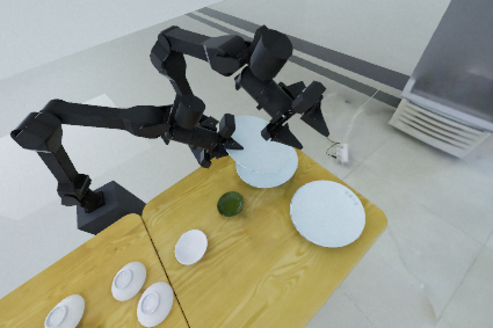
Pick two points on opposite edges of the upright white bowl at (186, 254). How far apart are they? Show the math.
Actual size ~ 8.7 cm
Opposite edges: (181, 237), (201, 257)
Apparent size = sqrt((201 - 181)**2 + (257 - 237)**2) = 28 px
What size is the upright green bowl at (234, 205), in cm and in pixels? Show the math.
Actual size ~ 8.8 cm
Opposite edges: (220, 214), (240, 194)
Apparent size = sqrt((240 - 220)**2 + (214 - 194)**2) = 28 px
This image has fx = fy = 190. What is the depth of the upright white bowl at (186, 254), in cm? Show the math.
Distance from the camera = focal length * actual size / apparent size = 190 * 8.7 / 28 = 59.0 cm
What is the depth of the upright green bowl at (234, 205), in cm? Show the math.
Distance from the camera = focal length * actual size / apparent size = 190 * 8.8 / 28 = 59.7 cm
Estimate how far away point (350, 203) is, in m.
0.573
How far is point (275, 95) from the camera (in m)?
0.381
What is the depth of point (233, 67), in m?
0.356
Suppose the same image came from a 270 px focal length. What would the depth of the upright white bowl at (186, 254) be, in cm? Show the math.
Distance from the camera = focal length * actual size / apparent size = 270 * 8.7 / 28 = 83.9 cm
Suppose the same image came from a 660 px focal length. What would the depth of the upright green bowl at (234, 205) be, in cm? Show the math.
Distance from the camera = focal length * actual size / apparent size = 660 * 8.8 / 28 = 207.4 cm
